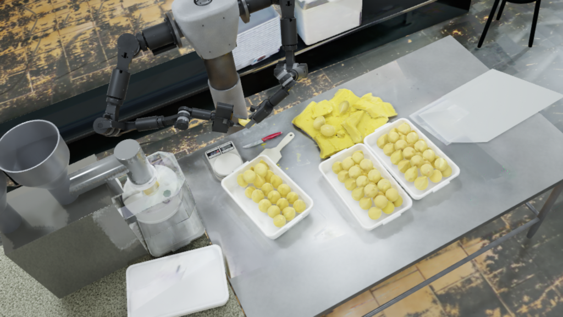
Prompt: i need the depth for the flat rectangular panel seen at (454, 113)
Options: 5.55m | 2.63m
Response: 2.63m

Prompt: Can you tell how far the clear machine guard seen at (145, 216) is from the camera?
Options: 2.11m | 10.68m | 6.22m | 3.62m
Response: 2.11m

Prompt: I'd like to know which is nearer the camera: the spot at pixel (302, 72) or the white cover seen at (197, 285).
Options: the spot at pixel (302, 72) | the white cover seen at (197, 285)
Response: the white cover seen at (197, 285)

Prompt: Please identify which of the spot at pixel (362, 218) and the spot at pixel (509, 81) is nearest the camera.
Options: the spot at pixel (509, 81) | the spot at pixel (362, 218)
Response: the spot at pixel (362, 218)

